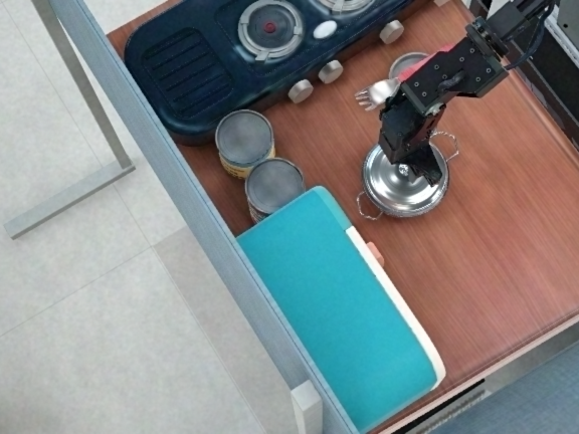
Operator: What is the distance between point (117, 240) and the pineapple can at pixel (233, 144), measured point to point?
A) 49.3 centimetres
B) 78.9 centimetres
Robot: B) 78.9 centimetres
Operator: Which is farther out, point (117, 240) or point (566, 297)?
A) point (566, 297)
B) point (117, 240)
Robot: B) point (117, 240)
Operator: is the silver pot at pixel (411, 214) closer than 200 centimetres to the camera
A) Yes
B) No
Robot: A) Yes
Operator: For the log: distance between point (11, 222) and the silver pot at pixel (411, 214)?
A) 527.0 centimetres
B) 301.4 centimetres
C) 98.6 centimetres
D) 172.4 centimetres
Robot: C) 98.6 centimetres
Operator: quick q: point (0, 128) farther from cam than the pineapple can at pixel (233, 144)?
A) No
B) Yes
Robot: B) Yes
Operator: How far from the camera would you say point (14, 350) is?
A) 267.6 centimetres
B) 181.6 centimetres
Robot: B) 181.6 centimetres
